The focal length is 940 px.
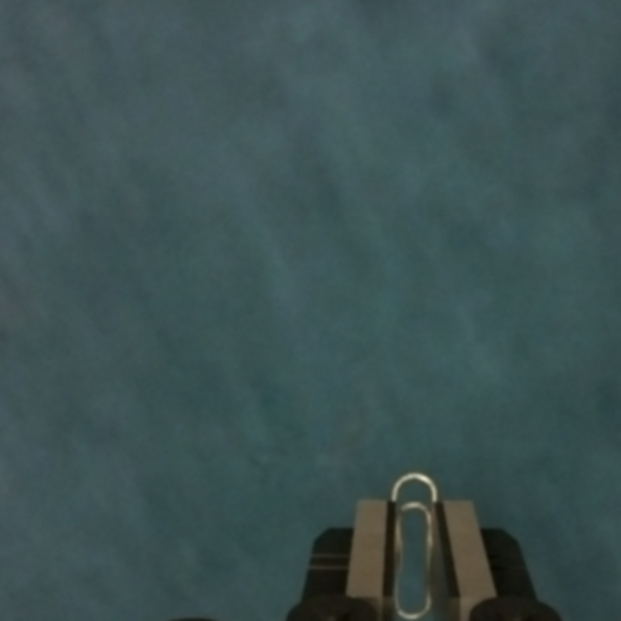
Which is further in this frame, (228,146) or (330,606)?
(228,146)

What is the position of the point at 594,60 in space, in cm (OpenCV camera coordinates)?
(6.0, -5.2, 19.9)

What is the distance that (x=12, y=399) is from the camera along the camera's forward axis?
224 millimetres

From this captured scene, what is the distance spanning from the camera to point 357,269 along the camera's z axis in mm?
211

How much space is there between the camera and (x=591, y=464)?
0.708 ft

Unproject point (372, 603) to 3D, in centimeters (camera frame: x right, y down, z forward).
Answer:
(0.9, 4.1, 12.6)

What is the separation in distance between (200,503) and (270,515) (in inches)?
0.68

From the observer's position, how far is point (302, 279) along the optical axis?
21.3cm

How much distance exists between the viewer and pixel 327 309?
0.701 feet

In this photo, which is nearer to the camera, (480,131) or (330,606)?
(330,606)

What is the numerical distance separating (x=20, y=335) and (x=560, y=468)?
129mm

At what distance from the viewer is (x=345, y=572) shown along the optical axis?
14.2 cm

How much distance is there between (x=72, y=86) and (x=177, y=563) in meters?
0.112

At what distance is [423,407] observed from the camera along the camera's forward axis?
21.6cm

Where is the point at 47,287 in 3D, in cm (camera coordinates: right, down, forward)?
(-5.9, -0.5, 21.8)

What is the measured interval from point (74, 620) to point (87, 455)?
0.146 feet

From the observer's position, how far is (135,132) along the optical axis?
210 millimetres

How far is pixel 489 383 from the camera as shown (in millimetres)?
214

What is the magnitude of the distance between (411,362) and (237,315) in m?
0.041

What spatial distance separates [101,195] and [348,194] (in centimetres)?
5.4
